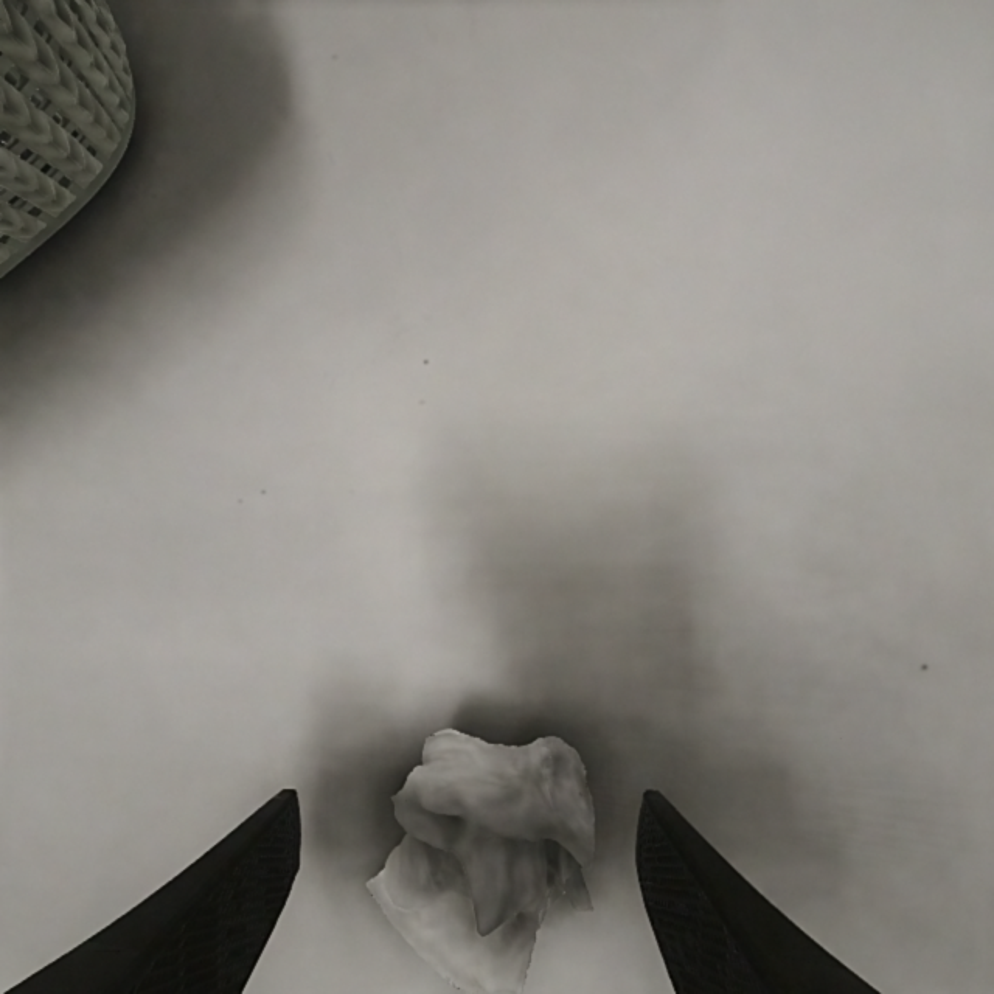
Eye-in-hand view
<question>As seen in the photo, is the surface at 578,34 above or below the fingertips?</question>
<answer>above</answer>
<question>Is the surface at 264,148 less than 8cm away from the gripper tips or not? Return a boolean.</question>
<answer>false</answer>
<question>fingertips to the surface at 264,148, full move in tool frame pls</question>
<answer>5.8cm left, then 18.1cm up, then 1.0cm forward</answer>
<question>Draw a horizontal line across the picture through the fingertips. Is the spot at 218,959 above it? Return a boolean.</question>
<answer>false</answer>
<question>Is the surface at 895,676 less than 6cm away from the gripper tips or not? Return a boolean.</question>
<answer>false</answer>
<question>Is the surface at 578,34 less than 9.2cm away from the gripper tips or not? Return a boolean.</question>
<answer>false</answer>
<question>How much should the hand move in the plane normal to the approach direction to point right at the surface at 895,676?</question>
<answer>12.3cm right, then 3.1cm up</answer>
